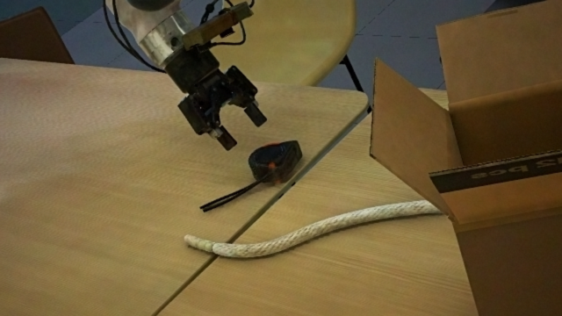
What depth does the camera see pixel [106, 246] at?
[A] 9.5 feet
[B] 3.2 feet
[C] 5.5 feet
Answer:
[C]
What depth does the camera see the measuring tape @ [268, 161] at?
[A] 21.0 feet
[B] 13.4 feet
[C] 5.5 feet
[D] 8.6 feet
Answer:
[C]
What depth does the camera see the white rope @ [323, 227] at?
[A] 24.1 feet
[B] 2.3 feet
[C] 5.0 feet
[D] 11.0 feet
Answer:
[C]
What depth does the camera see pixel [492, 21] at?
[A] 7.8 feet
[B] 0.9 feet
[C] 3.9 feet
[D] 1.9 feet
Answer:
[C]
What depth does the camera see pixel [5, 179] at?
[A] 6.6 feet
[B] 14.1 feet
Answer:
[A]
